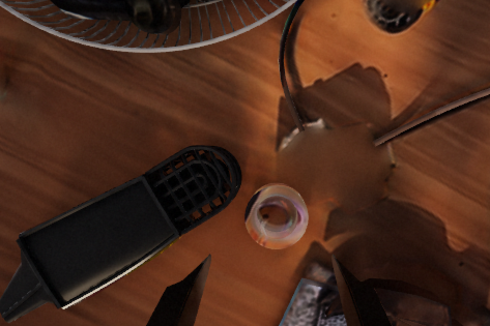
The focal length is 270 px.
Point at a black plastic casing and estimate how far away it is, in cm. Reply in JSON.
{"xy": [144, 226], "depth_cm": 19.1}
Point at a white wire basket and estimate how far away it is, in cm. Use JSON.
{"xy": [52, 30], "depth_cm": 18.6}
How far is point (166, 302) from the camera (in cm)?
11.3
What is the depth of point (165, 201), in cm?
19.5
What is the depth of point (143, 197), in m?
0.192
